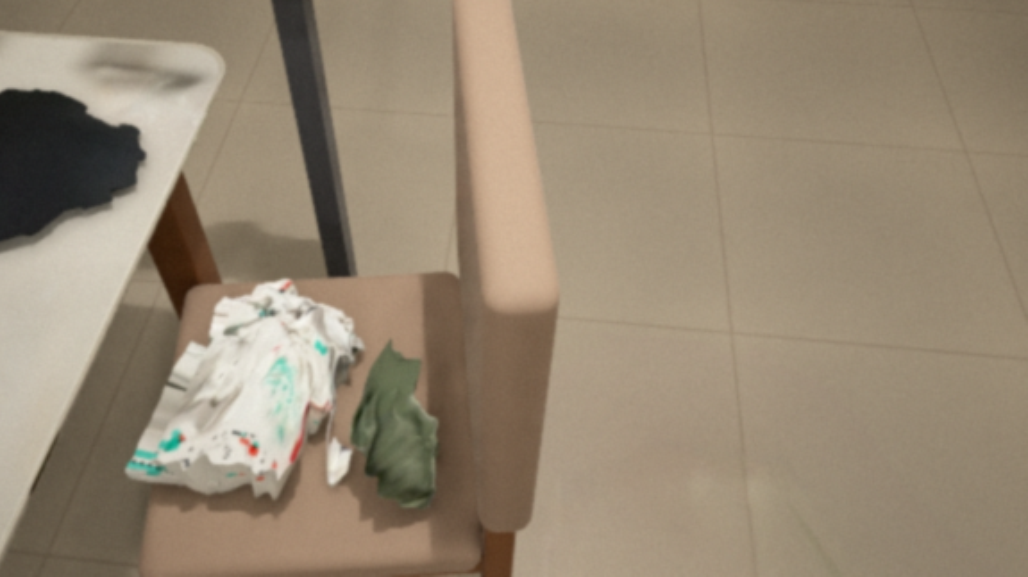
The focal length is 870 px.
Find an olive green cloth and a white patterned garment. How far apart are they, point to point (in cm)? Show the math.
Olive green cloth: pixel (413, 447), depth ~ 100.4 cm
White patterned garment: pixel (261, 381), depth ~ 102.9 cm
Offset across the image ~ 19.4 cm
Depth offset = 102.9 - 100.4 = 2.5 cm
Distance = sqrt(offset across the image**2 + depth offset**2) = sqrt(19.4**2 + 2.5**2) = 19.6 cm
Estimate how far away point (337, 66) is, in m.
2.341
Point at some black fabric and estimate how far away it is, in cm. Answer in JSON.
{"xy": [2, 184], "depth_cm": 90.2}
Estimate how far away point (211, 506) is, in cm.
104.0
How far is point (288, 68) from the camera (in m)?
1.221
